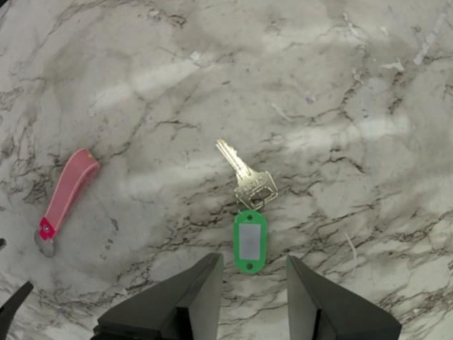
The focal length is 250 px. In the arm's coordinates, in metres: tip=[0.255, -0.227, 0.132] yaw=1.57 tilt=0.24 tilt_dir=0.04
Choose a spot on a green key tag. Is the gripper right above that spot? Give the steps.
Green key tag: pixel (246, 227)
Where the gripper would land: (253, 248)
Error right in the picture ≈ -0.004 m
Error up in the picture ≈ 0.016 m
Picture right, in the arm's axes = (cos(yaw), sin(yaw)) = (cos(1.57), sin(1.57)) = (0.001, 1.000)
Picture up, in the arm's axes = (-sin(yaw), cos(yaw)) = (-1.000, 0.001)
Move = error right * picture right + error up * picture up = -0.004 * (0.001, 1.000) + 0.016 * (-1.000, 0.001) = (-0.016, -0.004) m
Goal = tip + move = (0.255, -0.227) + (-0.016, -0.004) = (0.239, -0.231) m
Distance to move = sqrt((-0.016)^2 + (-0.004)^2) = 0.016 m
Lined up (within 0.02 m)? 0.016 < 0.02, so yes
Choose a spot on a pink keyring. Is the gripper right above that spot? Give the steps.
Pink keyring: pixel (69, 192)
Where the gripper would land: (253, 248)
Error right in the picture ≈ -0.131 m
Error up in the picture ≈ 0.046 m
Picture right, in the arm's axes = (cos(yaw), sin(yaw)) = (cos(1.57), sin(1.57)) = (0.001, 1.000)
Picture up, in the arm's axes = (-sin(yaw), cos(yaw)) = (-1.000, 0.001)
Move = error right * picture right + error up * picture up = -0.131 * (0.001, 1.000) + 0.046 * (-1.000, 0.001) = (-0.046, -0.131) m
Goal = tip + move = (0.255, -0.227) + (-0.046, -0.131) = (0.209, -0.358) m
Distance to move = sqrt((-0.046)^2 + (-0.131)^2) = 0.139 m
Lined up (within 0.02 m)? 0.139 >= 0.02, so no
